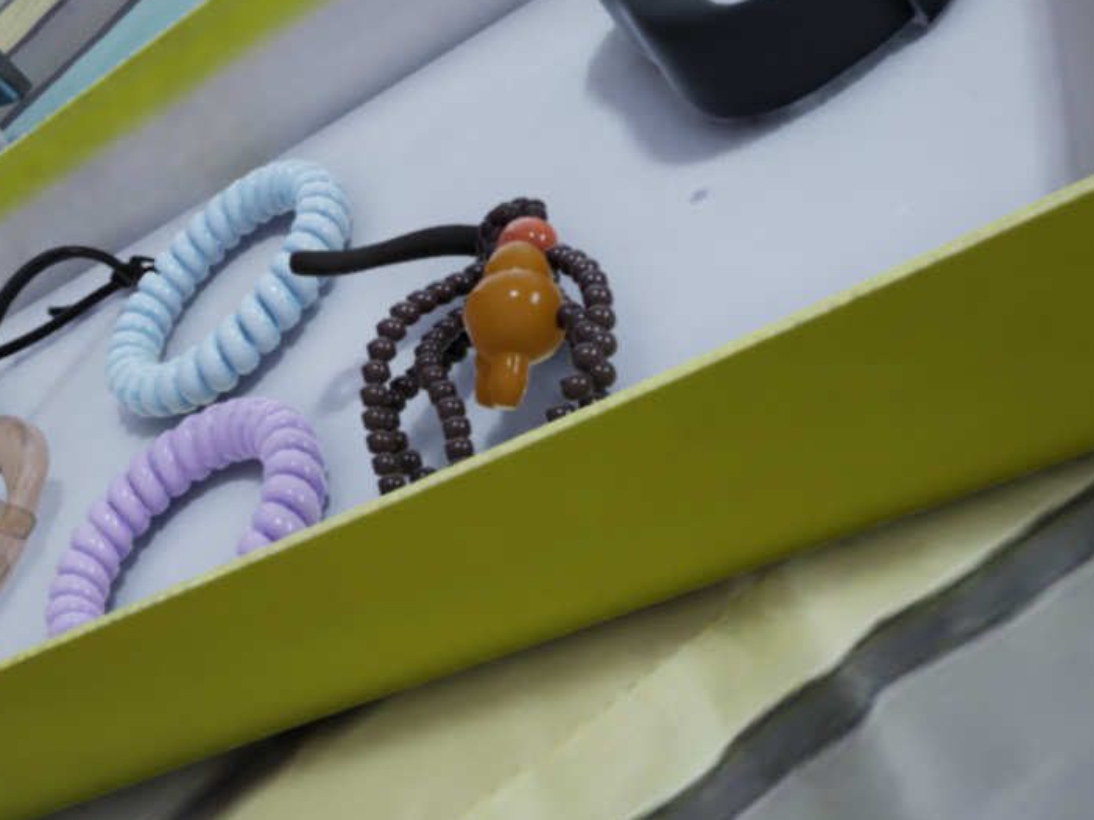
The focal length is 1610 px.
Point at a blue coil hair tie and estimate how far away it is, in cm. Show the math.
Location: (198, 242)
Edge pixels: (124, 408), (330, 170)
Apparent size = √((330 - 124)² + (408 - 170)²) = 315 px
True size ≈ 5.6 cm
Distance = focal length · true size / apparent size = 1610 · 5.6 / 315 = 28.6 cm
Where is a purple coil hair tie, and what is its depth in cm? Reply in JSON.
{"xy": [89, 552], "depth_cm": 26.0}
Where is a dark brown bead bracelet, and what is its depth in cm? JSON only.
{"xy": [524, 254], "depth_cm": 20.3}
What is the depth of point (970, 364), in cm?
14.8
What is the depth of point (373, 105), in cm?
31.1
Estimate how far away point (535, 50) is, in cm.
28.0
